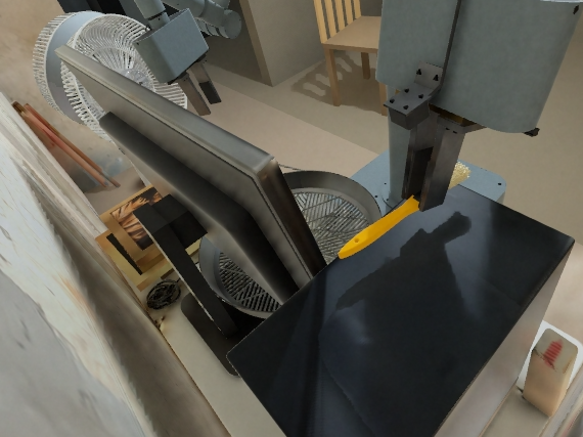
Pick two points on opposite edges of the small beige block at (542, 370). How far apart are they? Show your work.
Physical size ≈ 5.3 cm
Edges: (528, 366), (569, 378)
Size in pixels = √((569 − 528)² + (378 − 366)²) = 43 px
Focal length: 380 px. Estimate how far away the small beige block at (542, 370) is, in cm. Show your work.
Distance from the camera = focal length × physical size ÷ size in pixels = 380 × 5.3 ÷ 43 = 46.8 cm
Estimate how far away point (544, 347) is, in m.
0.486
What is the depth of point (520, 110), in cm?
25.6
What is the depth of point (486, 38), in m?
0.254
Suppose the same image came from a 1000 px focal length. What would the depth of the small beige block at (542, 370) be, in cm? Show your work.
Distance from the camera = focal length × physical size ÷ size in pixels = 1000 × 5.3 ÷ 43 = 123.3 cm
